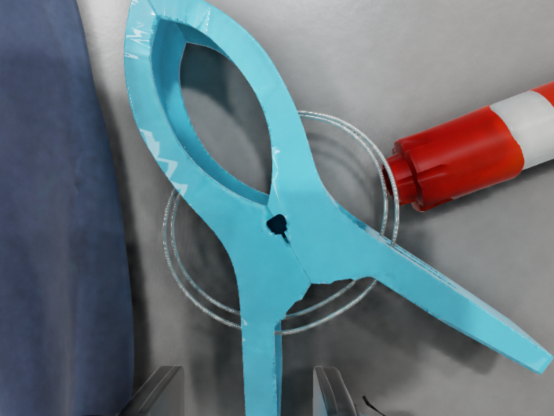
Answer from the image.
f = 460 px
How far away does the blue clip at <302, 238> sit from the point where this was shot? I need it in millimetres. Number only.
101
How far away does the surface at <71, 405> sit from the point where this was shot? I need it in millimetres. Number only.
115
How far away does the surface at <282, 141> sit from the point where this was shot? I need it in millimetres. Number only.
98
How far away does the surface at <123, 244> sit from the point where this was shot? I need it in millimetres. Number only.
122
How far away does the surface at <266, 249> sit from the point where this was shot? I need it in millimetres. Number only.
101
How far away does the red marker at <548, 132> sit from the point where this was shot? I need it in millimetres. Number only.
101
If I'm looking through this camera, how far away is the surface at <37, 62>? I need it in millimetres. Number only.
116
